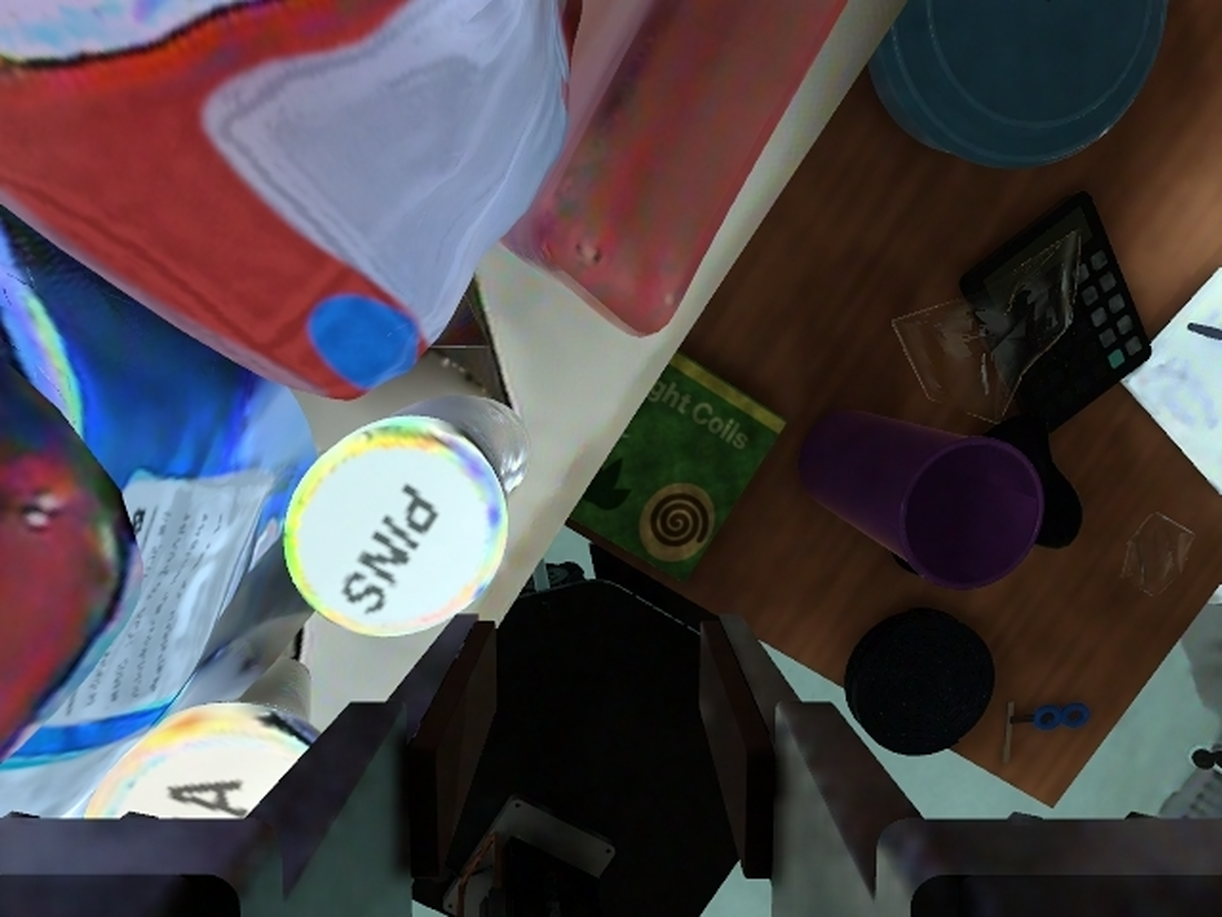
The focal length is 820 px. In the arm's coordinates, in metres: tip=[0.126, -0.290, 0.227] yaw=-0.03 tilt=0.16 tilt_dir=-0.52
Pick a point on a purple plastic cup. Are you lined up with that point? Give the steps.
Purple plastic cup: pixel (898, 493)
Spot straight below the gripper: (530, 439)
Offset right in the image ≈ 0.213 m
Offset up in the image ≈ -0.049 m
Image right, in the arm's axes = (cos(yaw), sin(yaw)) = (cos(-0.03), sin(-0.03)) = (1.000, -0.030)
Image up, in the arm's axes = (-sin(yaw), cos(yaw)) = (0.030, 1.000)
Move = offset right × image right + offset up × image up = 0.213 × (1.000, -0.030) + (-0.049) × (0.030, 1.000) = (0.212, -0.055) m
Target = tip + move = (0.126, -0.290) + (0.212, -0.055) = (0.338, -0.345) m
Length of the move = √(0.212² + (-0.055)²) = 0.219 m
Lined up (within 0.02 m)? 0.219 ≥ 0.02, so no
